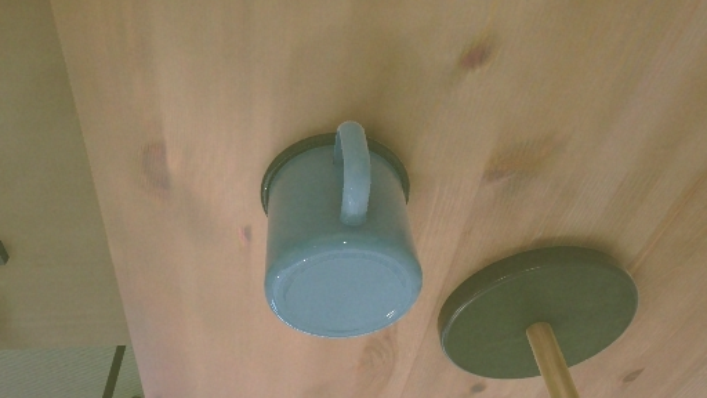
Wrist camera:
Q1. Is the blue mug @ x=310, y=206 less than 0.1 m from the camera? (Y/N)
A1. N

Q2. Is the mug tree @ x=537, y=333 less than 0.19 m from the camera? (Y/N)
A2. N

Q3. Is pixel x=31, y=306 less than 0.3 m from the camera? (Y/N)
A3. N

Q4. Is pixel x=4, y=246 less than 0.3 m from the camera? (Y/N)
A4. N

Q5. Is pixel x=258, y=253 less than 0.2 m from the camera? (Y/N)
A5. N

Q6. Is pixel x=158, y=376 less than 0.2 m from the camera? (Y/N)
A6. N

